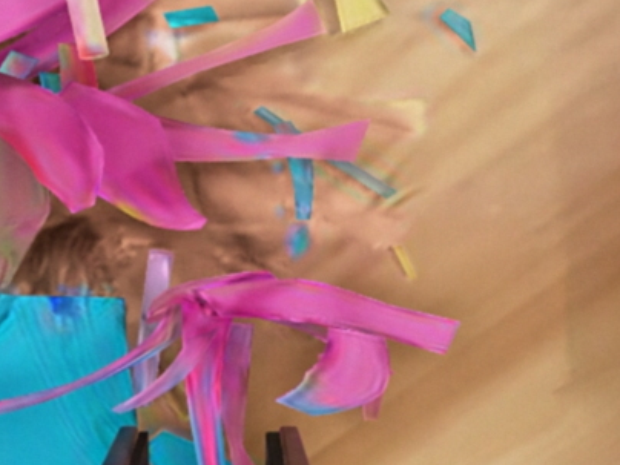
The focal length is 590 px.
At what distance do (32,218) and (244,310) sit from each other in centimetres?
6.0

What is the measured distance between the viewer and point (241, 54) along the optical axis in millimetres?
132

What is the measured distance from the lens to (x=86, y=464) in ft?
0.469

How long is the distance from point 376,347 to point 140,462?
0.178 feet

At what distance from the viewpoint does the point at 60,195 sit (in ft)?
0.380

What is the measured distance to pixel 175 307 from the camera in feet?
0.375

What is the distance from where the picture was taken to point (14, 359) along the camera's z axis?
0.136m

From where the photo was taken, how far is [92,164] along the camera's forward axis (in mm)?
116

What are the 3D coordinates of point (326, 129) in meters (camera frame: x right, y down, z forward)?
(0.003, -0.023, 0.138)

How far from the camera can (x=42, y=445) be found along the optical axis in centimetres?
14.2

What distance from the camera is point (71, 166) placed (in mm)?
115

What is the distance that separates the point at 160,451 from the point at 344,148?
91 millimetres

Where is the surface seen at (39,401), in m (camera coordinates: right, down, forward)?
(-0.061, 0.038, 0.125)

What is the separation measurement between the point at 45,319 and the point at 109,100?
0.182ft

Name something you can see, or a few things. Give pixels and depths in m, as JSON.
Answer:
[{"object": "pink fringed paper", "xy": [344, 316], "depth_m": 0.119}, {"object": "pink fringe", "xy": [114, 154], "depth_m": 0.122}, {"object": "long cream stick", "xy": [94, 42], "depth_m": 0.106}]
